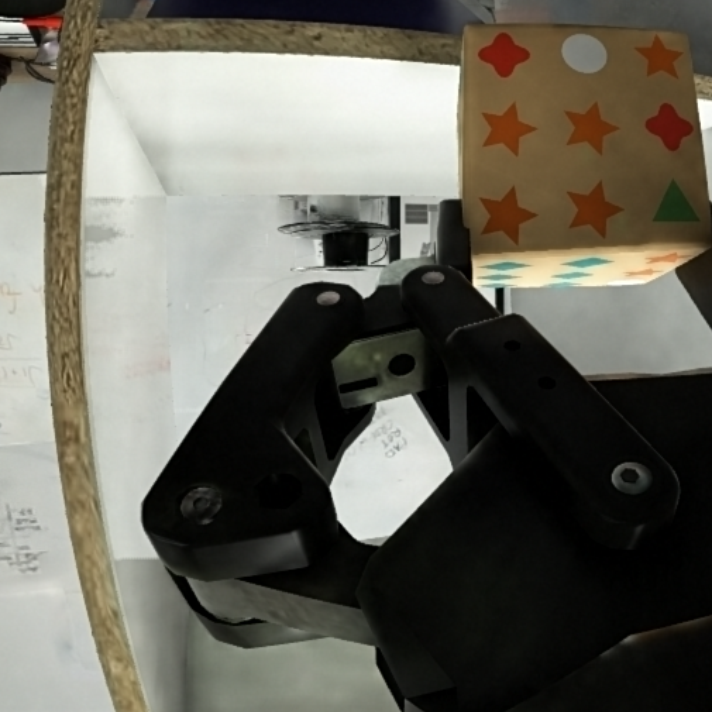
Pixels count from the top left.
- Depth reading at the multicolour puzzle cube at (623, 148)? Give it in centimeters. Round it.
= 13
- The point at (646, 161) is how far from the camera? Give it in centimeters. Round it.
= 12
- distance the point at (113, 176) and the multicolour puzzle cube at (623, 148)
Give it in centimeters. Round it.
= 20
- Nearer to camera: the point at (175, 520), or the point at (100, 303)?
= point at (175, 520)
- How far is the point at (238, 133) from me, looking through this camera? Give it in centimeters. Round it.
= 29
